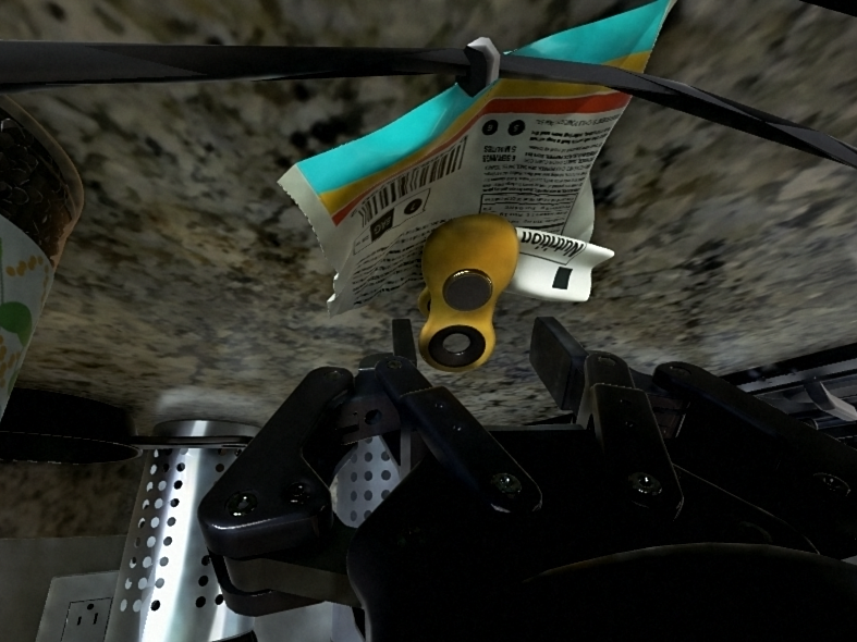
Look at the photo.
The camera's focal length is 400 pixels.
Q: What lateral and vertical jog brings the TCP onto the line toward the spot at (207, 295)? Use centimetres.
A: left: 11.8 cm, up: 1.1 cm
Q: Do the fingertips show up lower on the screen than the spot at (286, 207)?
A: yes
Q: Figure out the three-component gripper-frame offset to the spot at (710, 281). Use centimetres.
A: right: 11.2 cm, up: 1.8 cm, forward: 2.0 cm
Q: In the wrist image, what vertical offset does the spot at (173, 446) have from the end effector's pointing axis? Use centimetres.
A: down: 16.0 cm
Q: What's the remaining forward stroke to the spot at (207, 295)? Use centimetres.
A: 2.3 cm
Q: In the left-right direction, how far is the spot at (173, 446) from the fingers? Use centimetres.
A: left: 22.3 cm
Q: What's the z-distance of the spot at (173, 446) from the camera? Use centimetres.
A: 34.9 cm
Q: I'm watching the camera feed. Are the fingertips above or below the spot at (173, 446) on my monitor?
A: above
